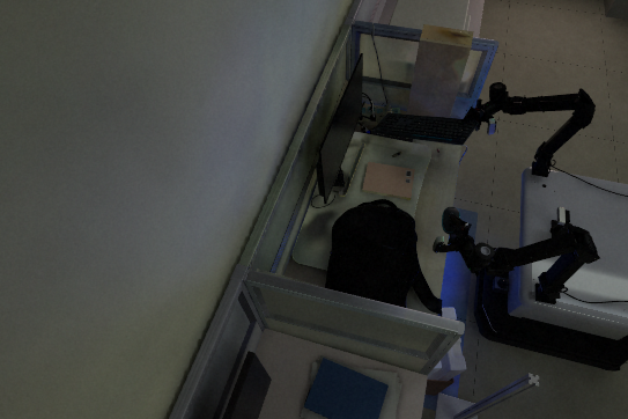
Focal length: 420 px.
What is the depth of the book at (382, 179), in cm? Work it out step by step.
Physical size ~ 20.8 cm
Edge pixels: (365, 176), (412, 184)
Size in pixels = sqrt((412 - 365)**2 + (184 - 176)**2) = 48 px
Distance = focal length * physical size / size in pixels = 420 * 20.8 / 48 = 182.0 cm
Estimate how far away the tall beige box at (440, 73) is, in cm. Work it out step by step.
Physical size ~ 20.6 cm
Edge pixels: (414, 68), (462, 77)
Size in pixels = sqrt((462 - 414)**2 + (77 - 68)**2) = 49 px
Distance = focal length * physical size / size in pixels = 420 * 20.6 / 49 = 176.6 cm
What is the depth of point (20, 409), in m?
0.577
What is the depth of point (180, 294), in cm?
96.6
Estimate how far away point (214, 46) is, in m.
0.862
